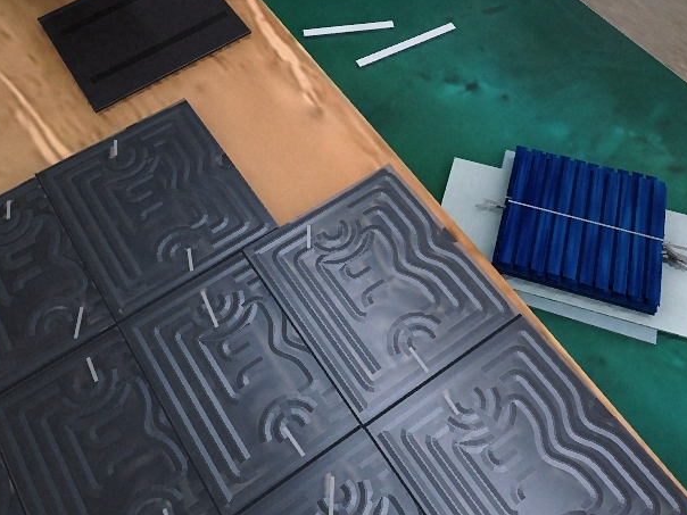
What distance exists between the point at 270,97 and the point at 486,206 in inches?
4.56

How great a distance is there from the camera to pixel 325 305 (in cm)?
20.7

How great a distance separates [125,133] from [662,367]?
25.4 centimetres

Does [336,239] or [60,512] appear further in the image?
[336,239]

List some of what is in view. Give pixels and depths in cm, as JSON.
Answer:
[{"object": "grey plate", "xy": [105, 54], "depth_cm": 26.5}, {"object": "embossed plate", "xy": [375, 267], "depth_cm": 21.4}]

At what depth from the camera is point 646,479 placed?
0.18m

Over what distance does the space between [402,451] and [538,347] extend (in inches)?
2.35

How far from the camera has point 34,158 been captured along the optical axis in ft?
0.81

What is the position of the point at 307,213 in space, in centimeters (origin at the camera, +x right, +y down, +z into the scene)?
(-1.4, -1.7, 22.4)

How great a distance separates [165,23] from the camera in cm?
27.2

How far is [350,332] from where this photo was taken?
0.20 metres

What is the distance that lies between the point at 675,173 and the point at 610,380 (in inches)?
4.89

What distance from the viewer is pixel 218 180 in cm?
23.3

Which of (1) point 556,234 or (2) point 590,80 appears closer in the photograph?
(1) point 556,234

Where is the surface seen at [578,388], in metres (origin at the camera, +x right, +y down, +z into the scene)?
(0.078, 0.044, 0.193)

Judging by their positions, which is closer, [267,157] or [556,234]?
[267,157]

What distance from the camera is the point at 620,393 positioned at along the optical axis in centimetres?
25.0

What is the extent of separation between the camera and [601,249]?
0.861ft
